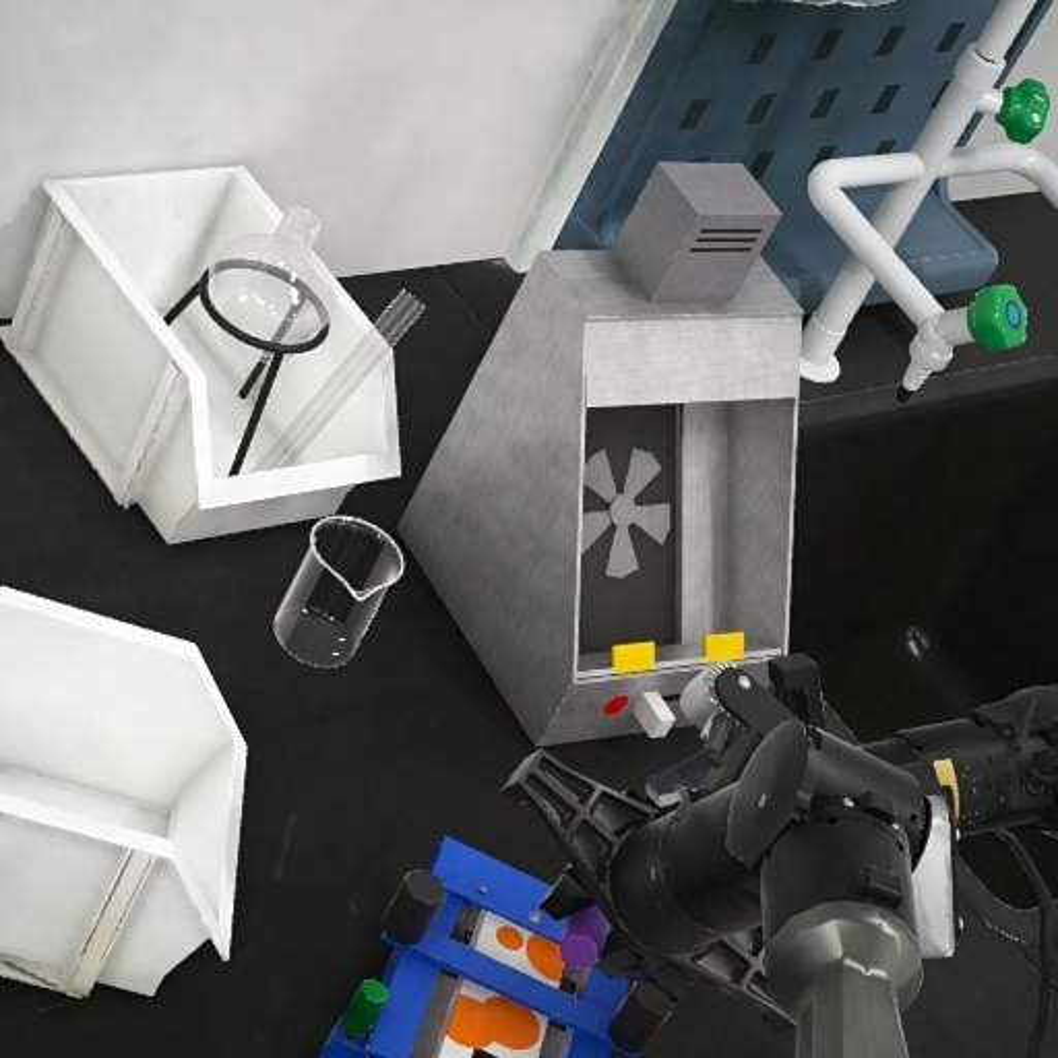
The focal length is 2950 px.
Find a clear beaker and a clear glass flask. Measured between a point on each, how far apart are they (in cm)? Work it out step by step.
Clear beaker: pixel (308, 625), depth ~ 167.0 cm
Clear glass flask: pixel (290, 296), depth ~ 167.4 cm
Gap in the image plane ~ 18.6 cm
Depth gap = 167.4 - 167.0 = 0.4 cm
Straight-line distance = sqrt(gap in the image plane**2 + depth gap**2) = sqrt(18.6**2 + 0.4**2) = 18.6 cm
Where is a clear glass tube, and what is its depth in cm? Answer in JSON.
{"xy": [321, 414], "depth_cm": 173.8}
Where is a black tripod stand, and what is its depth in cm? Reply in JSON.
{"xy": [265, 391], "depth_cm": 170.0}
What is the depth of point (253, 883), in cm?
154.7
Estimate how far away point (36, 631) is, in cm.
147.5
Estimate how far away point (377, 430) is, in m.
1.762
